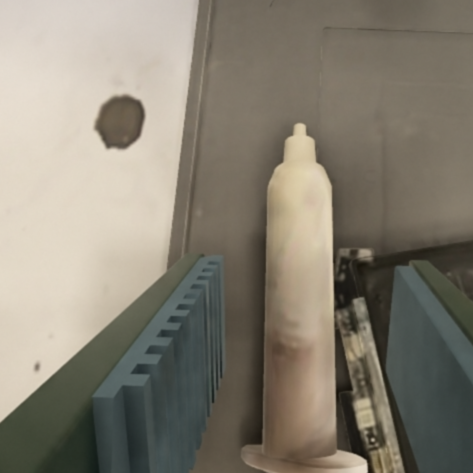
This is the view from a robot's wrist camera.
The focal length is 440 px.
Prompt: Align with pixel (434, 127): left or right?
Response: Right.

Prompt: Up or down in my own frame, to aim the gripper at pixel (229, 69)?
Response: Up.

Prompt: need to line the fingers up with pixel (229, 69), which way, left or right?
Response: Left.

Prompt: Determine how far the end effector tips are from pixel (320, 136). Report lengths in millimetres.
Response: 69 mm.

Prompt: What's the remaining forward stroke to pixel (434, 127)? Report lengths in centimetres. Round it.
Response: 6 cm.

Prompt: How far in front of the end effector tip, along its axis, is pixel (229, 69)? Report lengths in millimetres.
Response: 72 mm.

